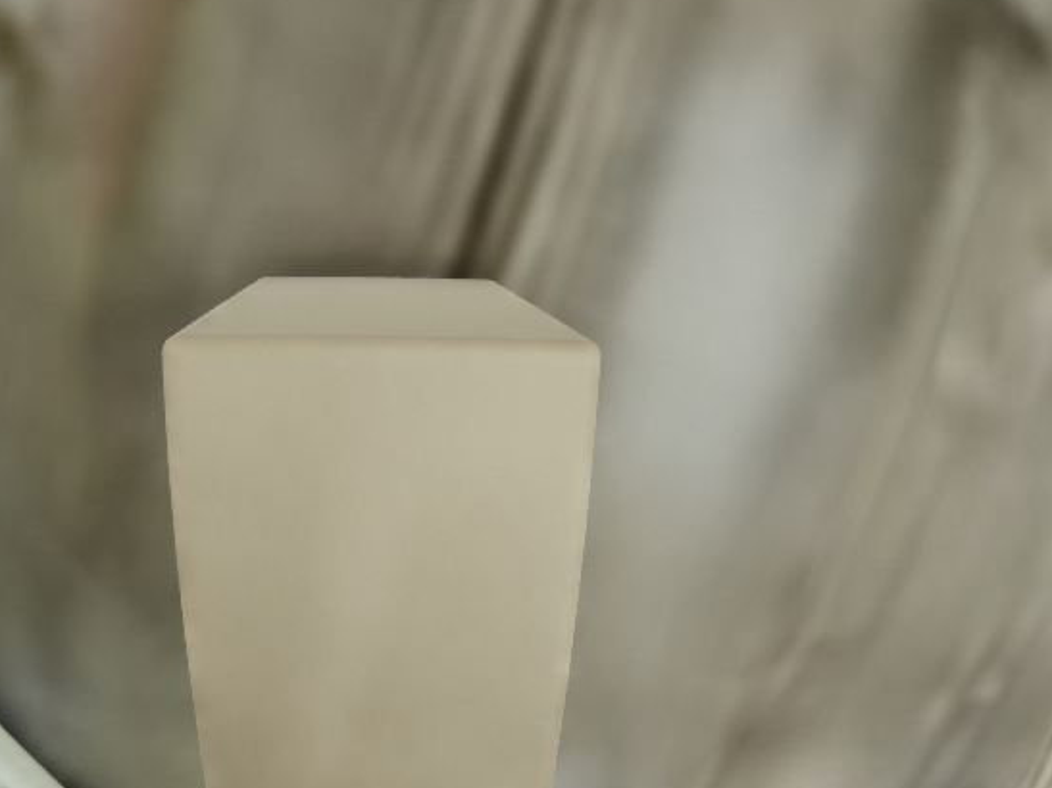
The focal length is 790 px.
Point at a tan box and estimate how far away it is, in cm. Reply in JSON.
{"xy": [470, 418], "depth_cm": 10.1}
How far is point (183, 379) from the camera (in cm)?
9.8
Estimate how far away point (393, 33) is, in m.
0.17
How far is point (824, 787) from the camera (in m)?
0.24
